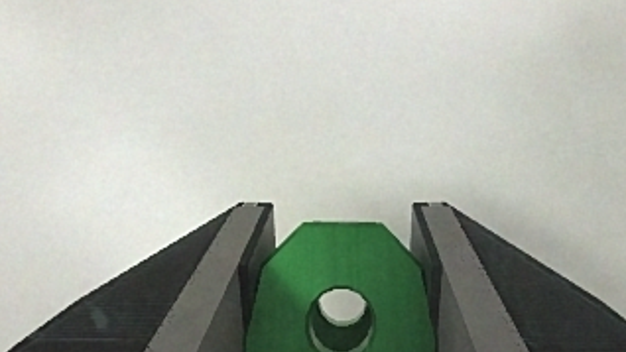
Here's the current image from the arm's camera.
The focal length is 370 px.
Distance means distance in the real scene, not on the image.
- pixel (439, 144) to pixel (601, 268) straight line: 6.6cm
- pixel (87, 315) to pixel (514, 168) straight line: 12.5cm
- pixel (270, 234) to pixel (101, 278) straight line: 8.7cm
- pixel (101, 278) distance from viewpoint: 13.7cm
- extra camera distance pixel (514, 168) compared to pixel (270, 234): 4.6cm
